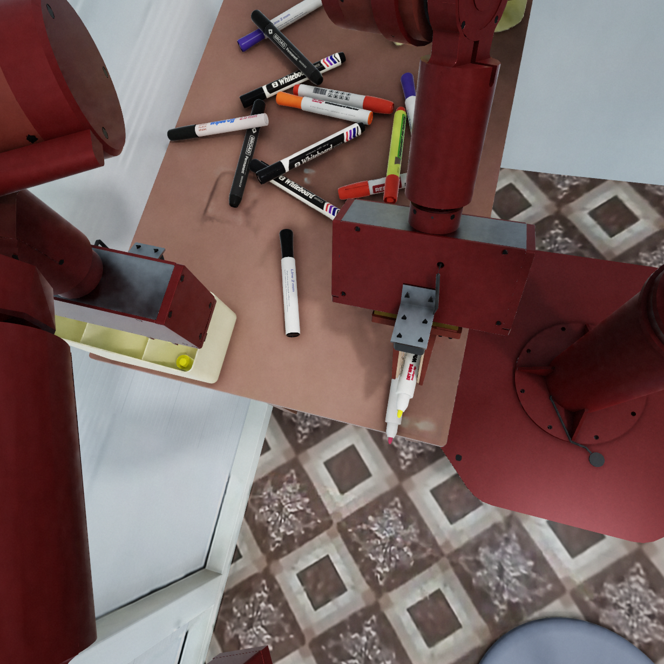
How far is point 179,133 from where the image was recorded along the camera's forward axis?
2.067 feet

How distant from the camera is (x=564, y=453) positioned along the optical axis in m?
0.958

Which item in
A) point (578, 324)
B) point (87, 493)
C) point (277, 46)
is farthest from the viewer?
point (578, 324)

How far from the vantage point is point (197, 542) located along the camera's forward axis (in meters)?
1.118

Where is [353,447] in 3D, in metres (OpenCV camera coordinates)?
(0.057, 0.302, 1.254)

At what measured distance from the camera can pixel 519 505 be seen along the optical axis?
3.102ft

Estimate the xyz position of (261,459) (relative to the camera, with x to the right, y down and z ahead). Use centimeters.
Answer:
(-19.0, 34.3, 128.4)

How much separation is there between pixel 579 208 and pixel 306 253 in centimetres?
107.4

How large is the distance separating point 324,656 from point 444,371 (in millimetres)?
968

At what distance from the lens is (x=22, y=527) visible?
12.3 cm

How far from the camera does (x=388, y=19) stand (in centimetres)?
27.5

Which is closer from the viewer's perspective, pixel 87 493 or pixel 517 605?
pixel 87 493

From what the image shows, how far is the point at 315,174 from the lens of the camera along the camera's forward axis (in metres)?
0.600

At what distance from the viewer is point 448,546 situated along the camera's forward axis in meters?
1.154

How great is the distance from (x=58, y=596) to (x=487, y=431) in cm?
96.2

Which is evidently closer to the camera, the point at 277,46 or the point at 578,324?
the point at 277,46

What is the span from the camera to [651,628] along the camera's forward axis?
104.6 cm

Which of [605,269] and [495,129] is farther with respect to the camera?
[605,269]

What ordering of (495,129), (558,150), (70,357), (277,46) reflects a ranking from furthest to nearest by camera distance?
(558,150), (277,46), (495,129), (70,357)

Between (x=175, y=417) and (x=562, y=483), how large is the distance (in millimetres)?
763

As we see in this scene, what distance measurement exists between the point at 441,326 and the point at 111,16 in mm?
554

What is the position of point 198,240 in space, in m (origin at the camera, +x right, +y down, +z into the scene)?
(-0.167, -0.114, 0.601)

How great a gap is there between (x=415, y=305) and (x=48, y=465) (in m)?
0.282
